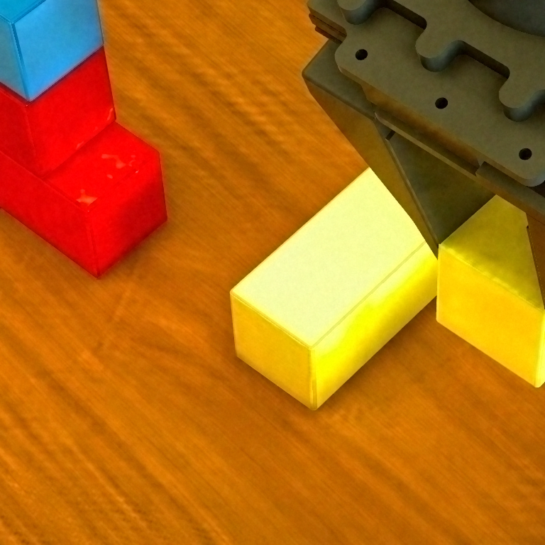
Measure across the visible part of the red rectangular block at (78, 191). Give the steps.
Actual size ≈ 4.1 cm
Opposite edges: (44, 239), (126, 128)
Size in the image = √((126 - 44)² + (239 - 128)²) = 138 px
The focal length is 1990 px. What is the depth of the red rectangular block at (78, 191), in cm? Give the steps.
Distance from the camera = focal length · actual size / size in the image = 1990 · 4.1 / 138 = 59.1 cm
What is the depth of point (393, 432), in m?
0.524
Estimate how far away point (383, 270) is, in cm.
52.1
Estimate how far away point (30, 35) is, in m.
0.506
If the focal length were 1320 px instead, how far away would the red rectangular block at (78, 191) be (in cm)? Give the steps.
Distance from the camera = focal length · actual size / size in the image = 1320 · 4.1 / 138 = 39.2 cm
